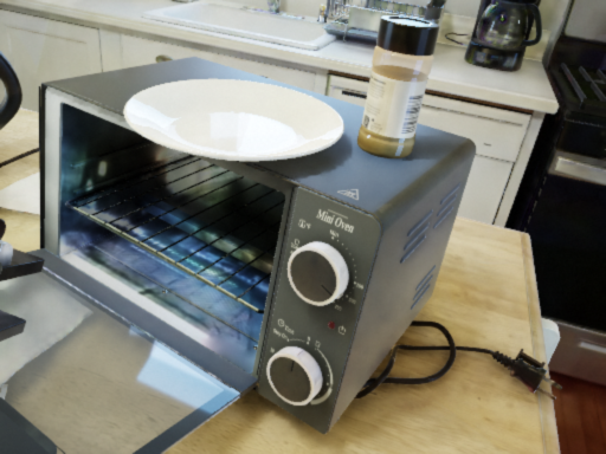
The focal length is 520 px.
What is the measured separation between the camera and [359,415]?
1.497 feet

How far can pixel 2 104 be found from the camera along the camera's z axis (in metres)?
0.718

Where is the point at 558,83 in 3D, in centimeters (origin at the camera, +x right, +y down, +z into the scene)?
(82.3, -46.4, 169.3)

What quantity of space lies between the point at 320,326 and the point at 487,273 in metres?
0.372

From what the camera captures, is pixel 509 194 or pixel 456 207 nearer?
pixel 456 207

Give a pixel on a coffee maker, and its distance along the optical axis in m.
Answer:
(497,18), 1.692 m

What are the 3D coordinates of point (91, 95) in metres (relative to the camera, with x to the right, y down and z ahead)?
(-0.189, -0.118, 0.470)

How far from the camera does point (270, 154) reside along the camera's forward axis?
1.286 ft

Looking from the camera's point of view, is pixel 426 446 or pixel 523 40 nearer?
pixel 426 446

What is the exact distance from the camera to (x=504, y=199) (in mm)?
1663

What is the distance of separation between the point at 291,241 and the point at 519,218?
1.501m

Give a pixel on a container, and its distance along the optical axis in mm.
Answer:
[398,110], 401 mm

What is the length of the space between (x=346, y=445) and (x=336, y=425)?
20 millimetres

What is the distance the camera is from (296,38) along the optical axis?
2061 mm

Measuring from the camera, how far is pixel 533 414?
482 millimetres

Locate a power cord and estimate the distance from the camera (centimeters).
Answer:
[521,371], 50.8 centimeters

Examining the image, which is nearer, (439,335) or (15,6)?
(439,335)

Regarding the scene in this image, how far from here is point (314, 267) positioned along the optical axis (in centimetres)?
35.0

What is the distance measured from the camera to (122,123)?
44.7 centimetres

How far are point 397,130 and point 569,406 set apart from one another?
1.686 meters

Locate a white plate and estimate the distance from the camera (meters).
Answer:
(265, 118), 0.461 meters
